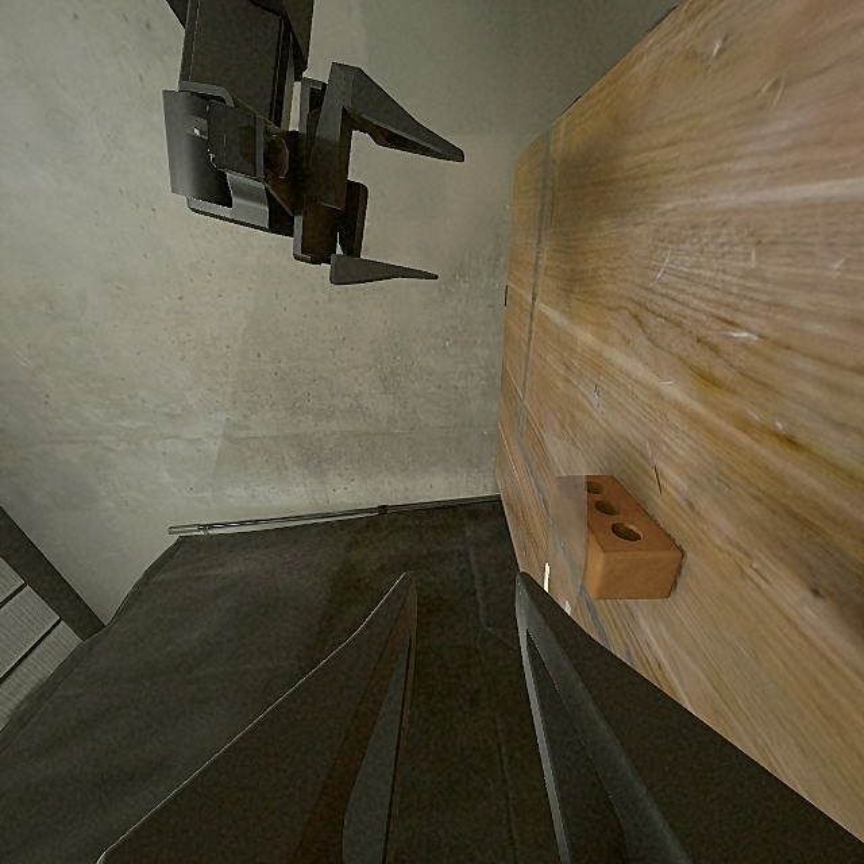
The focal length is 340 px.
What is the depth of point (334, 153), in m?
0.216
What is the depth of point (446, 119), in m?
0.616
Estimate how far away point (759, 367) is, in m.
0.165
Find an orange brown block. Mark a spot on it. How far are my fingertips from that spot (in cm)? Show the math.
Where the fingertips would meet: at (465, 589), depth ≈ 10.4 cm
Orange brown block: at (633, 546), depth ≈ 22.5 cm
Ahead = object depth - fingertip depth = 22.5 - 10.4 = 12.1 cm
Right of the fingertips ≈ 12.3 cm
Down from the fingertips ≈ 2.8 cm
Total distance = √(ahead² + right² + down²) = √(12.1² + 12.3² + 2.8²) = 17.5 cm
